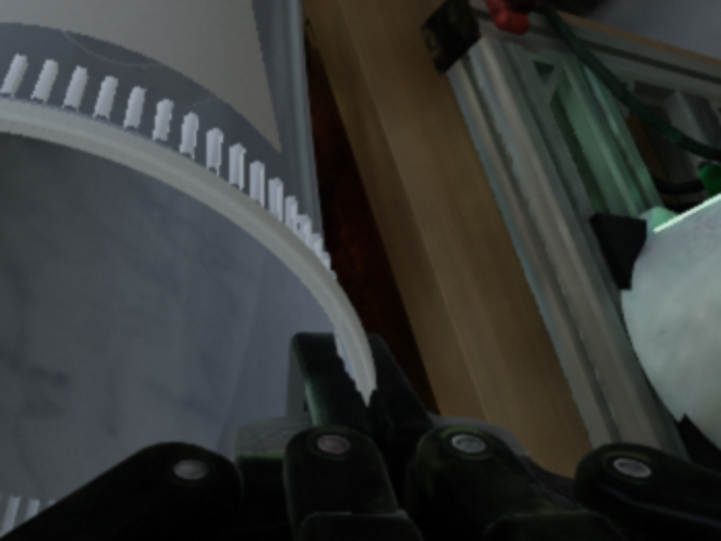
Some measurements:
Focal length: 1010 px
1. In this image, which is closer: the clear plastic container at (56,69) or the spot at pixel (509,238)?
The clear plastic container at (56,69)
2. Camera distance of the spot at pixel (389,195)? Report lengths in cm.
58.4 centimetres
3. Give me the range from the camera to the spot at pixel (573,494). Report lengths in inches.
5.1 inches
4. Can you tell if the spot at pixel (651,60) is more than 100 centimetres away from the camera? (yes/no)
No
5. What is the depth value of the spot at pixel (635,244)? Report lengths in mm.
603 millimetres
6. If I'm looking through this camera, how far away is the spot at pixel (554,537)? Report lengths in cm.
10.3 centimetres
